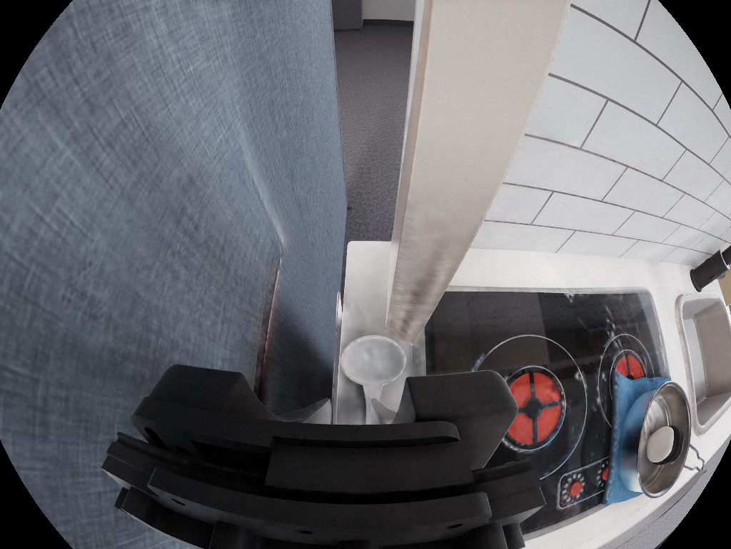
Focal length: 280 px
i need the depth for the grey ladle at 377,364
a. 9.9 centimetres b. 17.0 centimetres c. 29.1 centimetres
b
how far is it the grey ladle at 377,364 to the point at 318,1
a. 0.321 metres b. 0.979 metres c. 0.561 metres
c
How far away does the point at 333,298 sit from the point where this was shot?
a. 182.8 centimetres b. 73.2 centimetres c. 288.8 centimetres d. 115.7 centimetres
b
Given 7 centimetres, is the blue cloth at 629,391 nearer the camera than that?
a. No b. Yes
a
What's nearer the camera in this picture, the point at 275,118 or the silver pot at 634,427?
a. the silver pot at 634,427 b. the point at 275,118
a
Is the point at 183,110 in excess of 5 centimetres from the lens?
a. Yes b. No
a
